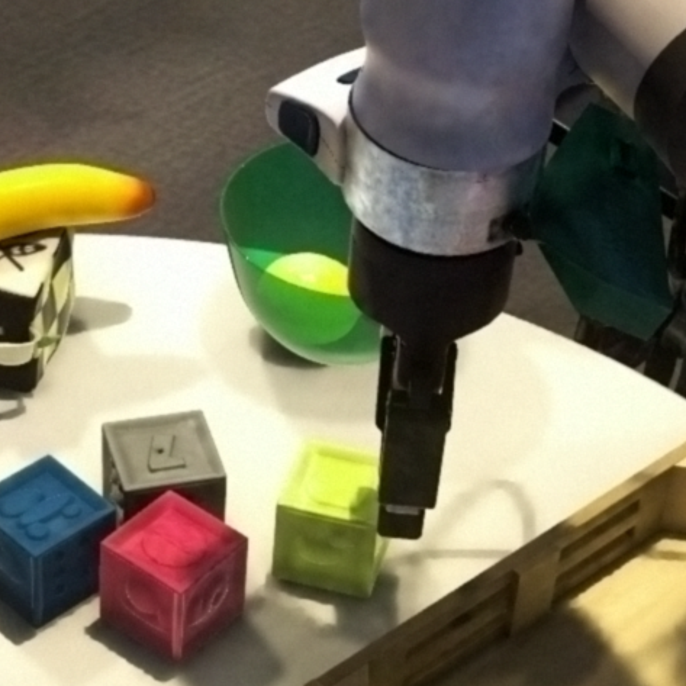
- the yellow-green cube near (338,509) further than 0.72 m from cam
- Yes.
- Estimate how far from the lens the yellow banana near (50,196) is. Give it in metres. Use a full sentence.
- The yellow banana near (50,196) lies at roughly 1.41 m from the camera.
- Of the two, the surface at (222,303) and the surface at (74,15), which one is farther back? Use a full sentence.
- Of the surface at (222,303) and the surface at (74,15), the one with the larger depth is the surface at (74,15).
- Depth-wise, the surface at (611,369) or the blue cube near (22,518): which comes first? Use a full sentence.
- The surface at (611,369) and the blue cube near (22,518) differ in depth, and the closer of them is the blue cube near (22,518).
